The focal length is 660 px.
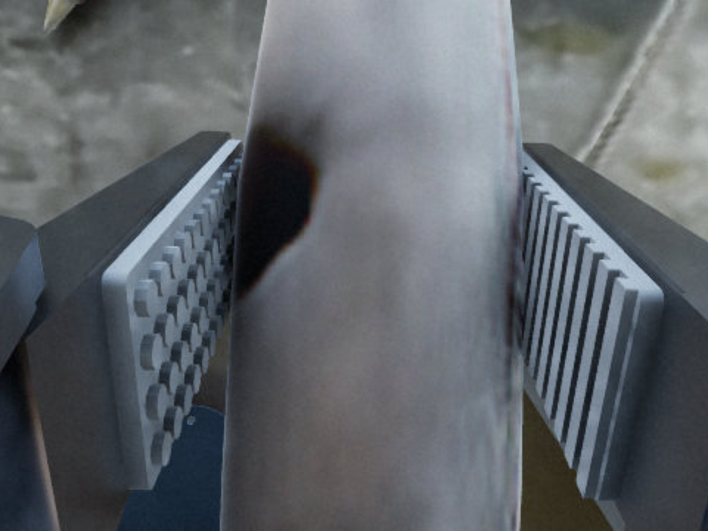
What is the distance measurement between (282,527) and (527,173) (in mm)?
54

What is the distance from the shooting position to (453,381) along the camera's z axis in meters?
0.078

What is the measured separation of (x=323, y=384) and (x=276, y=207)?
0.023 m

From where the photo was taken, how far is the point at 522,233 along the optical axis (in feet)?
0.288

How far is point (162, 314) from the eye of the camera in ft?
0.202

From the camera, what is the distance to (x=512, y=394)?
0.083m

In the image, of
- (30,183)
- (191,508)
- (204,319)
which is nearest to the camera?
(204,319)

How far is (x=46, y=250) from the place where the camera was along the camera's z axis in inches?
2.17

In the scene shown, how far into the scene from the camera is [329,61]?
0.281 feet

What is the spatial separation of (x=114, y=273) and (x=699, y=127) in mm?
162

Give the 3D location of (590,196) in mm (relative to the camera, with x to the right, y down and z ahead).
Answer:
(27, -8, 75)

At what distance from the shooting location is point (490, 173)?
3.27 inches

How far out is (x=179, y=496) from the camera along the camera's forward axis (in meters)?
0.896

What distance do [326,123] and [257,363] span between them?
31 millimetres

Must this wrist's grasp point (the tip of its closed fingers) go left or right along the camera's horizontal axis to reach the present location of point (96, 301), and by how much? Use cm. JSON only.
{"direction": "left", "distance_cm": 2.3}

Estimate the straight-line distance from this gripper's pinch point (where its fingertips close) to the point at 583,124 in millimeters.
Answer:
89

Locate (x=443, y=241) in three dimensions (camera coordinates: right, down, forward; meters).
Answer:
(0.011, -0.003, 0.080)

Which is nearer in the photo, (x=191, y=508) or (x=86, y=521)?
(x=86, y=521)

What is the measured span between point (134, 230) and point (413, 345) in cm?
3.4

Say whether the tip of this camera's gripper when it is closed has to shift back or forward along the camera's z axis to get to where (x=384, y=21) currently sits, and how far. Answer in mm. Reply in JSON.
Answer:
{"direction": "back", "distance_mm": 20}

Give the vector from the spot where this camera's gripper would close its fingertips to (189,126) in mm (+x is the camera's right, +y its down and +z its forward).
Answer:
(-45, -27, 63)

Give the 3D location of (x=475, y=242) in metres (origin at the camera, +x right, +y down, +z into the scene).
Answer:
(0.015, -0.003, 0.081)

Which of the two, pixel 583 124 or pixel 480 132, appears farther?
pixel 583 124

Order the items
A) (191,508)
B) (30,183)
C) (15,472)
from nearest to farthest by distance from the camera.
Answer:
1. (15,472)
2. (30,183)
3. (191,508)

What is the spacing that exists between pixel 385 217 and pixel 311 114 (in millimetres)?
17

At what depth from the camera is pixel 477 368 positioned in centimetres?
7.9

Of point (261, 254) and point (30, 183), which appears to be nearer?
point (261, 254)
